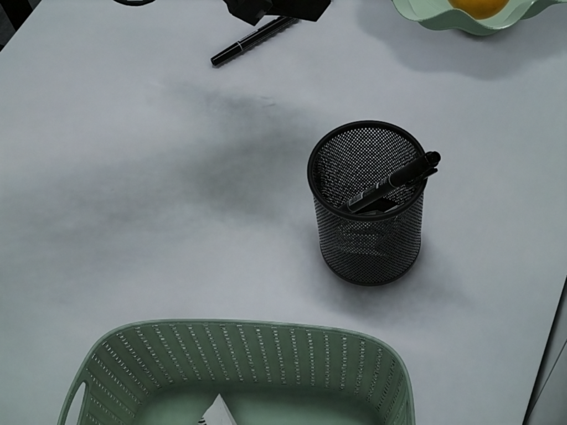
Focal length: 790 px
Operator: Could you work out the distance between the black mesh pen holder located at column 392, row 267 and the spot at pixel column 462, row 336? (Unit: mm)
Robot: 71 mm
Operator: How far does the black mesh pen holder located at column 392, row 267 lie from the point of view of this shot? (Unit: mm)
Robot: 590 mm
Operator: Checking: how far is the spot at pixel column 267, row 400 from my camera right now? (Unit: mm)
Robot: 568 mm
Operator: Is the green basket located at column 170, row 398 less than 1400 mm away from where the picture was taken? Yes or no?
Robot: yes
